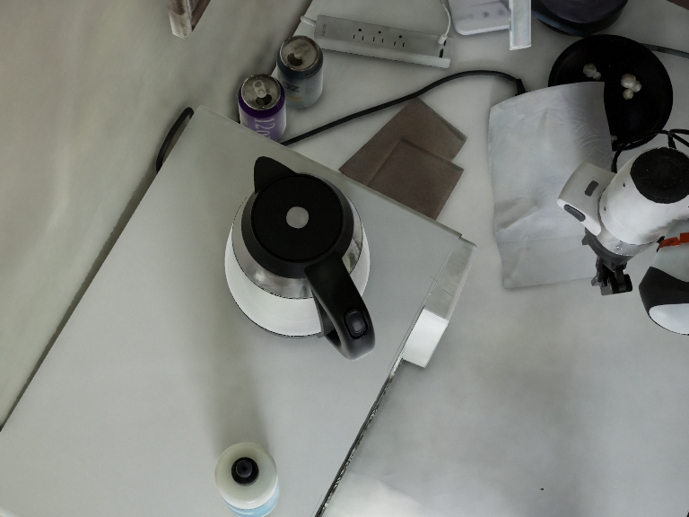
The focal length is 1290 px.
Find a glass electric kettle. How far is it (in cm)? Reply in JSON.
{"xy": [298, 228], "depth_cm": 128.1}
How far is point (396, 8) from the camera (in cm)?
194.8
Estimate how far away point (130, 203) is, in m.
1.539
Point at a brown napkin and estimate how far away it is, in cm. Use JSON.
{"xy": [413, 119], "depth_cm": 189.6}
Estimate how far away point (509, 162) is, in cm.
186.7
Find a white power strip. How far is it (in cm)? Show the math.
Position in the image: (352, 39)
Opposite edges: (314, 30), (451, 54)
Span in the image = √((451 − 314)² + (54 − 30)²) = 139 px
Real span ≈ 20.4 cm
Depth = focal length × real span / span in the image = 1290 × 20.4 / 139 = 189.3 cm
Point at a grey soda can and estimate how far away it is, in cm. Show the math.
Position in the image: (294, 57)
Opposite edges: (276, 71), (322, 71)
Span in the image = 322 − 276 = 46 px
Real span ≈ 6.5 cm
Depth = focal length × real span / span in the image = 1290 × 6.5 / 46 = 182.3 cm
